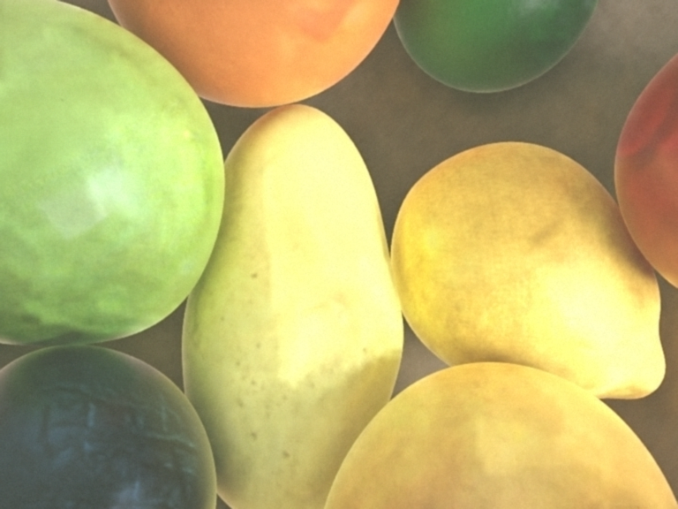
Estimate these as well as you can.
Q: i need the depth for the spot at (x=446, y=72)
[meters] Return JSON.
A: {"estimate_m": 0.183}
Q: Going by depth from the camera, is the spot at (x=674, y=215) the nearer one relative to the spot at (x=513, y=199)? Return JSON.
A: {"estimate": true}
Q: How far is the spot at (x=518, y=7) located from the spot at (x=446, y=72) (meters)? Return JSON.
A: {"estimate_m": 0.027}
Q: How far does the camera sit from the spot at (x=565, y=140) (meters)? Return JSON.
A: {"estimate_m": 0.215}
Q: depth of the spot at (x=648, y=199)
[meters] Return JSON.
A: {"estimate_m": 0.137}
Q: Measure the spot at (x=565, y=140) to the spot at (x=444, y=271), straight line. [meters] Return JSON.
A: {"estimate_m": 0.085}
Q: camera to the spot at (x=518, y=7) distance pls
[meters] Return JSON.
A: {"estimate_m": 0.163}
